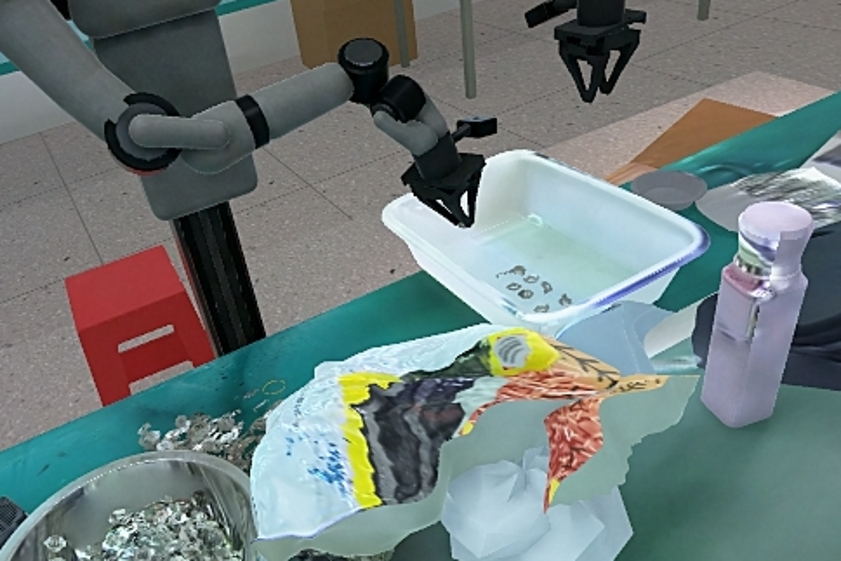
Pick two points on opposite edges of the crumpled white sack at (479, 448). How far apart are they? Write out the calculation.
Physical span ≈ 33.1 cm
Endpoints: (262, 438), (627, 456)
Span in the image = √((627 - 262)² + (456 - 438)²) = 365 px
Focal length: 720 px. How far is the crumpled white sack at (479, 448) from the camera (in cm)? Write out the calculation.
Depth = focal length · physical span / span in the image = 720 · 33.1 / 365 = 65.3 cm
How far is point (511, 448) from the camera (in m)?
0.659
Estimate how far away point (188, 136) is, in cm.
79.9
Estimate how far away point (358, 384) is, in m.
0.751
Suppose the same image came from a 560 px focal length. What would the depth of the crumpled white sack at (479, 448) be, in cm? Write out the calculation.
Depth = focal length · physical span / span in the image = 560 · 33.1 / 365 = 50.8 cm
